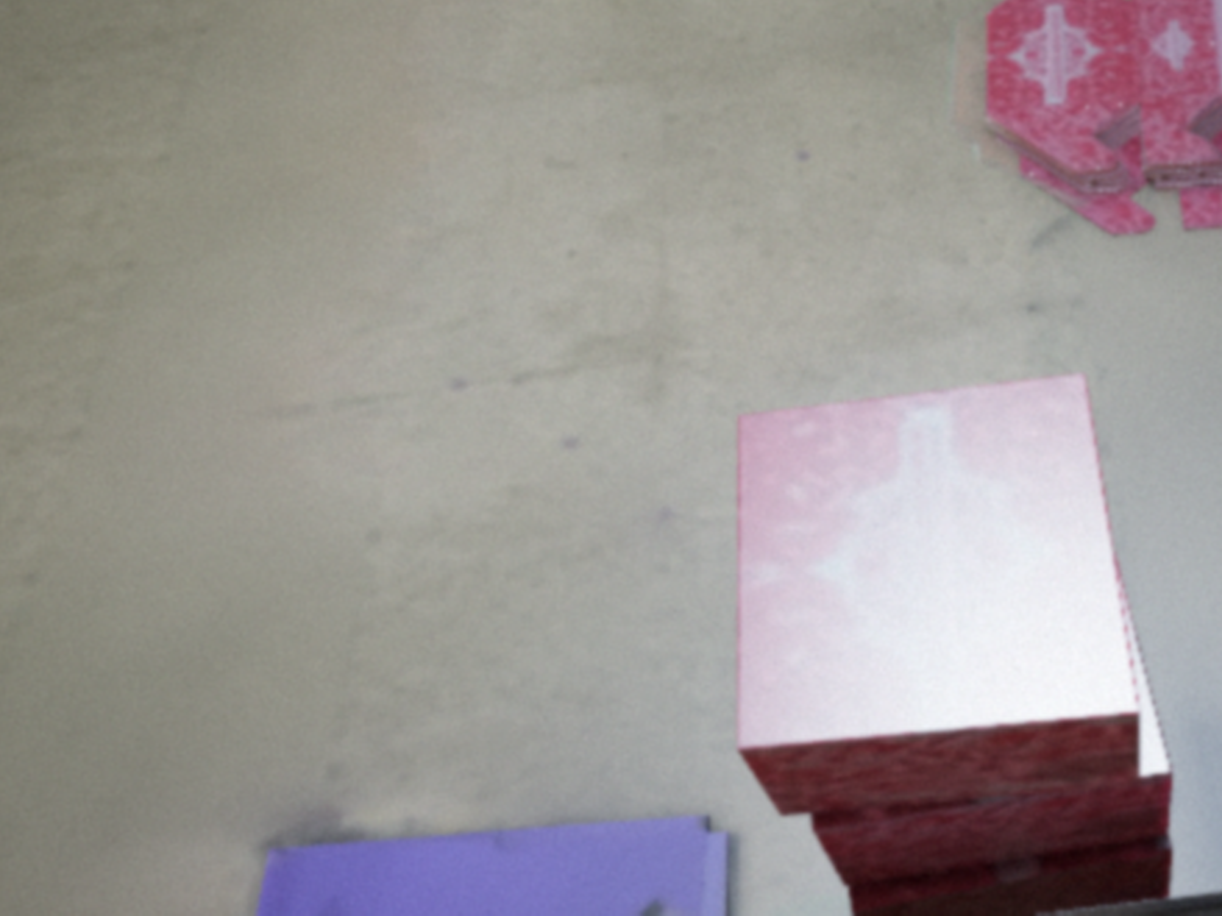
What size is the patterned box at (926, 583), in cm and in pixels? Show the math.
Real size ≈ 15.7 cm
Edges: (911, 392), (945, 801)
Size in pixels = √((945 - 911)² + (801 - 392)²) = 410 px
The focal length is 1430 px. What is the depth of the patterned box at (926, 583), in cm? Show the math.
Depth = focal length × real size / size in pixels = 1430 × 15.7 / 410 = 54.8 cm
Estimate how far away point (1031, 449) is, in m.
0.549
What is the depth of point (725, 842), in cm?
103.3
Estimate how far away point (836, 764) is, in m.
0.517
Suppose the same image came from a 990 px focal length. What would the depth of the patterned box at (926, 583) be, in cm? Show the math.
Depth = focal length × real size / size in pixels = 990 × 15.7 / 410 = 37.9 cm
